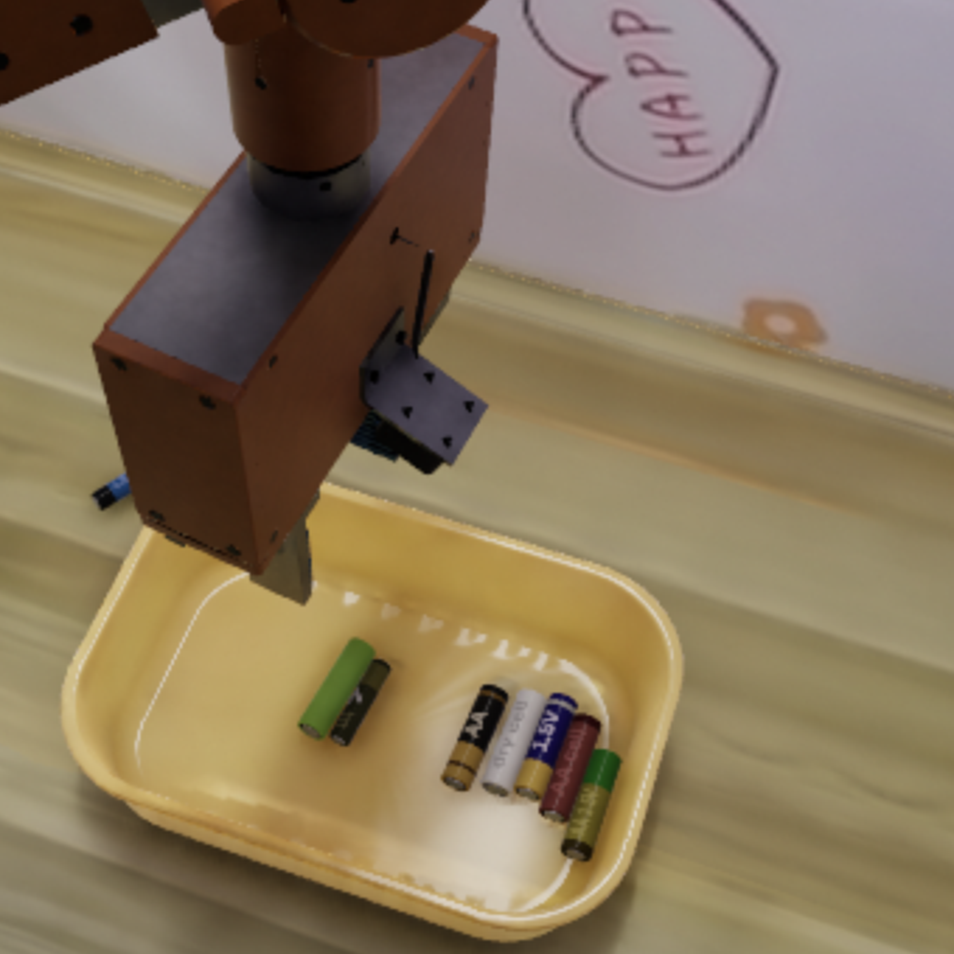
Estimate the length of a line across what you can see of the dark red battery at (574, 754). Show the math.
Actual size ≈ 5.1 cm
Endpoints: (552, 819), (589, 715)
Size in the image = √((589 - 552)² + (819 - 715)²) = 110 px
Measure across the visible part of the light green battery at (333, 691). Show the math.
Actual size ≈ 5.1 cm
Endpoints: (308, 734), (364, 641)
Size in the image = √((364 - 308)² + (734 - 641)²) = 109 px
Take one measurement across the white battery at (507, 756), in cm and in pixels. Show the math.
Actual size ≈ 5.2 cm
Endpoints: (493, 793), (534, 690)
Size in the image = √((534 - 493)² + (793 - 690)²) = 111 px
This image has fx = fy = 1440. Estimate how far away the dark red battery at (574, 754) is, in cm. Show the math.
Distance from the camera = focal length · actual size / size in the image = 1440 · 5.1 / 110 = 66.8 cm
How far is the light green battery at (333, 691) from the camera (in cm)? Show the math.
Distance from the camera = focal length · actual size / size in the image = 1440 · 5.1 / 109 = 67.4 cm
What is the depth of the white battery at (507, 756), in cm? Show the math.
Distance from the camera = focal length · actual size / size in the image = 1440 · 5.2 / 111 = 67.5 cm
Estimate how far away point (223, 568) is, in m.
0.699
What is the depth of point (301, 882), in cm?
62.6
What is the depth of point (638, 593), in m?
0.629
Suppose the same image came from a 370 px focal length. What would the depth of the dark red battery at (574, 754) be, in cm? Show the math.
Distance from the camera = focal length · actual size / size in the image = 370 · 5.1 / 110 = 17.2 cm
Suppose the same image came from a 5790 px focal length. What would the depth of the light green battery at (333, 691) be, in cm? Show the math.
Distance from the camera = focal length · actual size / size in the image = 5790 · 5.1 / 109 = 270.9 cm
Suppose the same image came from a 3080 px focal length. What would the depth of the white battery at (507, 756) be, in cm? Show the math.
Distance from the camera = focal length · actual size / size in the image = 3080 · 5.2 / 111 = 144.3 cm
